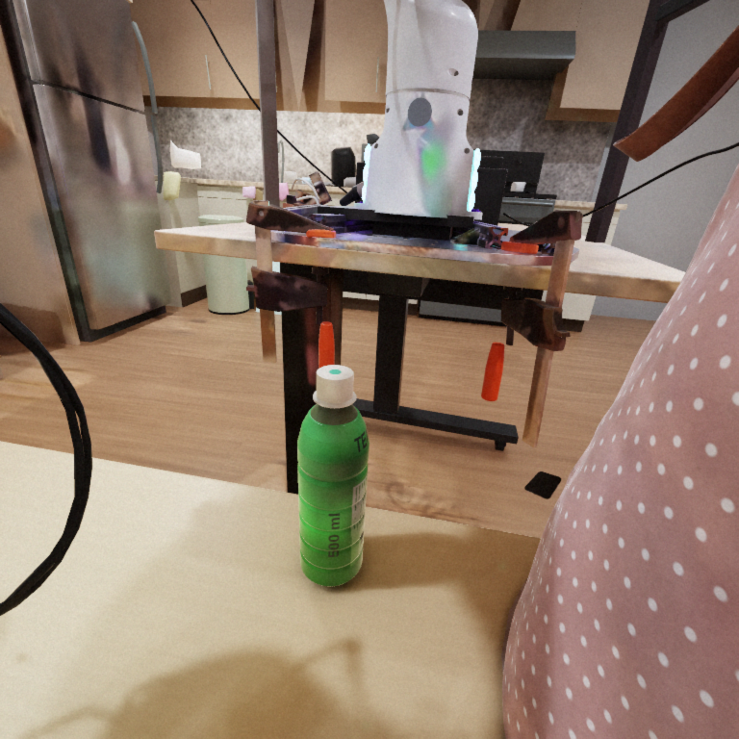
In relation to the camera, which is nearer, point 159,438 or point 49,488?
point 49,488

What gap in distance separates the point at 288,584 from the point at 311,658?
0.07 metres

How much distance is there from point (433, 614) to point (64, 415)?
1.59 meters

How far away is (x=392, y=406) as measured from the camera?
54.92 inches

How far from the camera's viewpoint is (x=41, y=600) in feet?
1.14

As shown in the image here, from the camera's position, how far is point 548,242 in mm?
423

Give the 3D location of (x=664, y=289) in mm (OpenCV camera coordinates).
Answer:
(309, -84, 412)

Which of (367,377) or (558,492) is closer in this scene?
(558,492)

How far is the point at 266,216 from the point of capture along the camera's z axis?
18.71 inches

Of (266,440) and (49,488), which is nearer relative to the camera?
(49,488)

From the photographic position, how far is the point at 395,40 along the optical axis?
0.47m

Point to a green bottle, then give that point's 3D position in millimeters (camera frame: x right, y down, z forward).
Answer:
(334, 484), at (-29, 94, 320)

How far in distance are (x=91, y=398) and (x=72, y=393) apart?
1.63 meters

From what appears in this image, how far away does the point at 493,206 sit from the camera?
880 mm

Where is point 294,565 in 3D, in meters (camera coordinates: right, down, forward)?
(-0.075, 0.197, 0.394)

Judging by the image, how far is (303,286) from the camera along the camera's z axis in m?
0.52

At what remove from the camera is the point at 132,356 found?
1.95 m

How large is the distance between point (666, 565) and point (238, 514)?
41.0 cm
